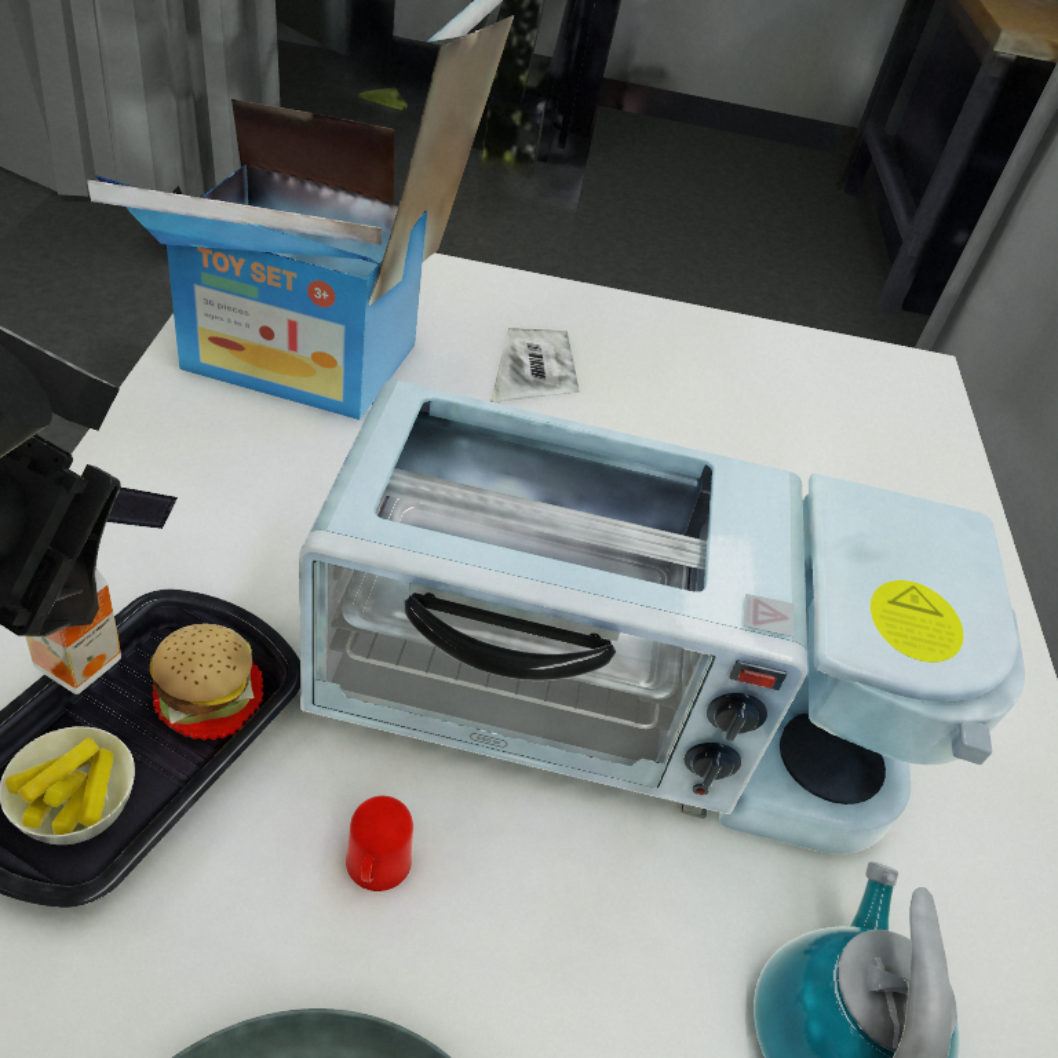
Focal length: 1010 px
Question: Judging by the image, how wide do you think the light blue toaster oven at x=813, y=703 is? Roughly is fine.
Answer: roughly 25 centimeters

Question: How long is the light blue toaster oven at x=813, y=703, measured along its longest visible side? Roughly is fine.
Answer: roughly 44 centimeters

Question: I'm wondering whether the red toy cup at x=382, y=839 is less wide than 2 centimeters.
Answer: nope

